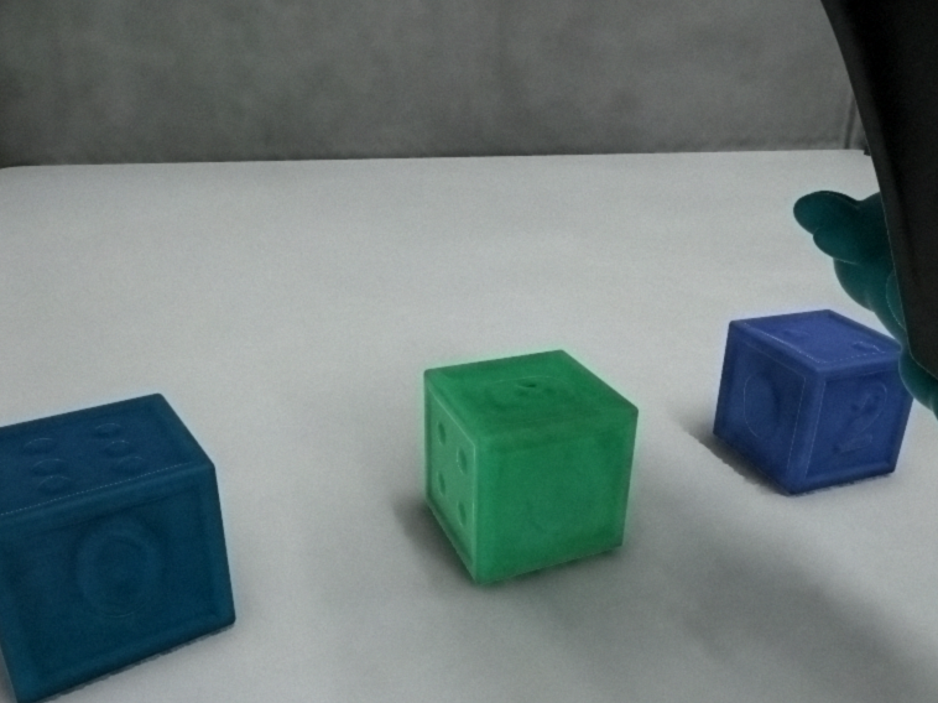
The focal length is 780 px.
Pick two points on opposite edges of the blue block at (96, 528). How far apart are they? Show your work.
Physical size ≈ 7.3 cm
Edges: (71, 412), (126, 665)
Apparent size = sqrt((126 - 71)^2 + (665 - 412)^2) = 259 px
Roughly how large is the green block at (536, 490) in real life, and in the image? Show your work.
Physical size ≈ 7.3 cm
Edges: (517, 356), (548, 566)
Apparent size = sqrt((548 - 517)^2 + (566 - 356)^2) = 212 px
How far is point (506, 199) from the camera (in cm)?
79.4
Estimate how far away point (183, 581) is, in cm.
21.2
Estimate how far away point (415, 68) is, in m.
0.976
